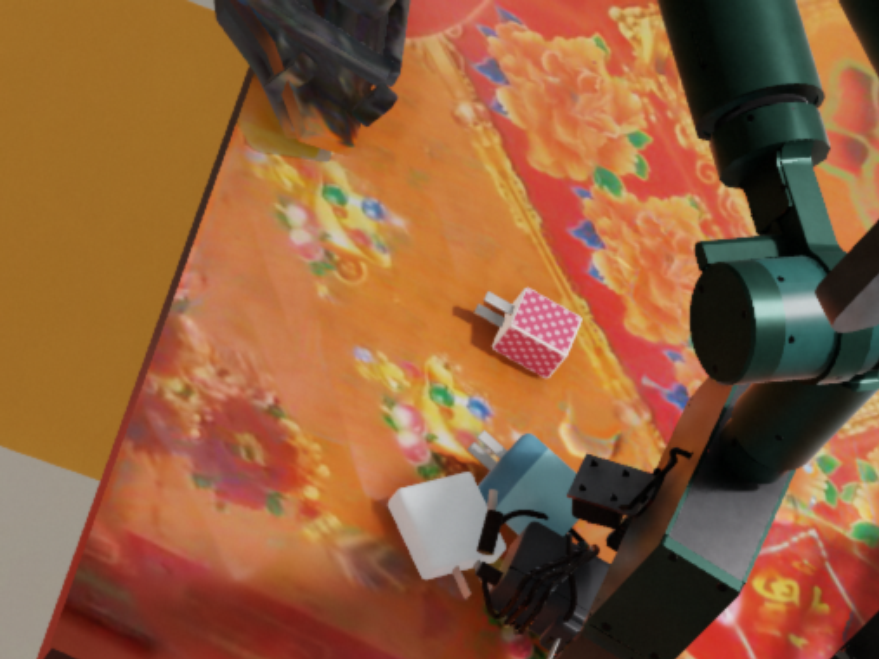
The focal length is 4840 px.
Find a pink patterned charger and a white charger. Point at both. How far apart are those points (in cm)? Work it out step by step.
Pink patterned charger: pixel (541, 351), depth: about 244.4 cm
White charger: pixel (442, 545), depth: about 236.4 cm
Difference in the image plane: about 10.6 cm
Depth difference = 244.4 - 236.4 = 8.0 cm
Distance = sqrt(difference in the image plane^2 + depth difference^2) = sqrt(10.6^2 + 8.0^2) = 13.3 cm
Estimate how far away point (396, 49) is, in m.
2.47
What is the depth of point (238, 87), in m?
2.90
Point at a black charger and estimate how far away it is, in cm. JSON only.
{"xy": [564, 571], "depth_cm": 236.5}
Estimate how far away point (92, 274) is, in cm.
278.8
